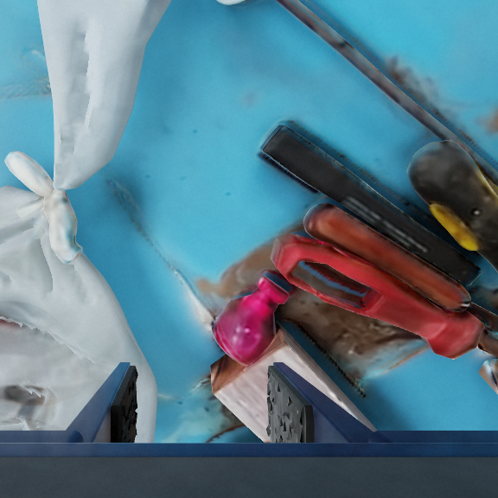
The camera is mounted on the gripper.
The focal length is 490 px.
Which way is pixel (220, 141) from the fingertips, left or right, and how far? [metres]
right 0.012 metres
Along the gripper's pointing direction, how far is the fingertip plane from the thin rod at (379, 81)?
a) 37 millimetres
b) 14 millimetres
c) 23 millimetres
a) 37 millimetres
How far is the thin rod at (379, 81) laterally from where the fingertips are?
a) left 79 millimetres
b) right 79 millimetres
b) right 79 millimetres
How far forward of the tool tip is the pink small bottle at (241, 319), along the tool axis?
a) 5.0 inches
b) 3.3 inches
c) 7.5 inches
b) 3.3 inches
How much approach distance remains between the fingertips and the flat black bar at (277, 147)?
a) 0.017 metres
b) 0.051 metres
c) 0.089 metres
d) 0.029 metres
b) 0.051 metres
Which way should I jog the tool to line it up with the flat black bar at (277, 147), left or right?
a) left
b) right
b) right
